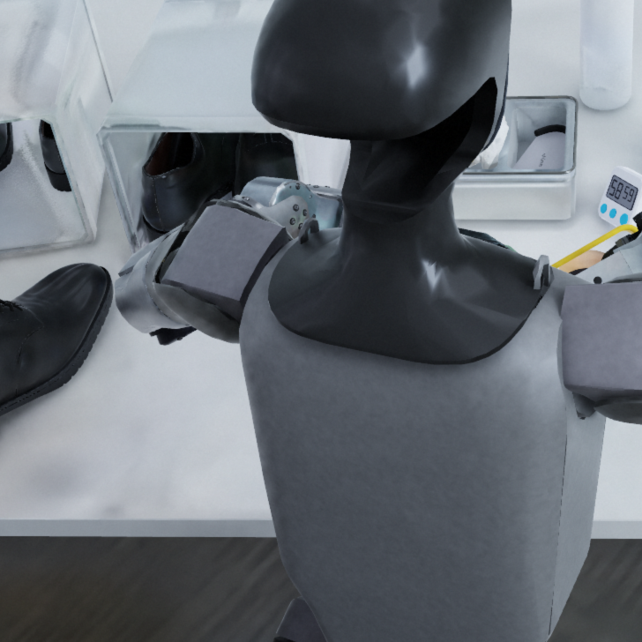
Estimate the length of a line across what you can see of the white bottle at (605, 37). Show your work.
Physical size ≈ 6.0 cm
Edges: (579, 37), (632, 37)
Size in the image = 632 − 579 = 53 px
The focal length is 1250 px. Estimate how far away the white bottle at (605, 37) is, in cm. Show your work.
Distance = focal length × physical size ÷ size in the image = 1250 × 6.0 ÷ 53 = 141.5 cm
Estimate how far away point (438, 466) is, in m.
0.699
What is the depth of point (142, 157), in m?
1.387
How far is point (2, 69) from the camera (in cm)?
139.4
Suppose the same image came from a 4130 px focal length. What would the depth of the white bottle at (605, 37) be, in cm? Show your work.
Distance = focal length × physical size ÷ size in the image = 4130 × 6.0 ÷ 53 = 467.5 cm
